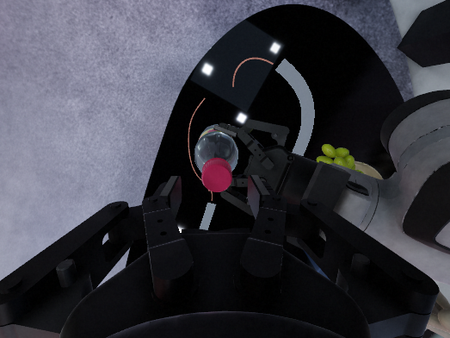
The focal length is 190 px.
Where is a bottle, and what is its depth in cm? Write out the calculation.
Position in the image: (209, 143)
Edges: (194, 149), (238, 149)
Size in the image = 238 - 194 = 44 px
Real size ~ 5.8 cm
Distance = focal length * real size / size in the image = 190 * 5.8 / 44 = 25.0 cm
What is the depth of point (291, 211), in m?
0.108
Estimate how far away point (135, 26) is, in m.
0.691
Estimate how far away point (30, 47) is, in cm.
69.9
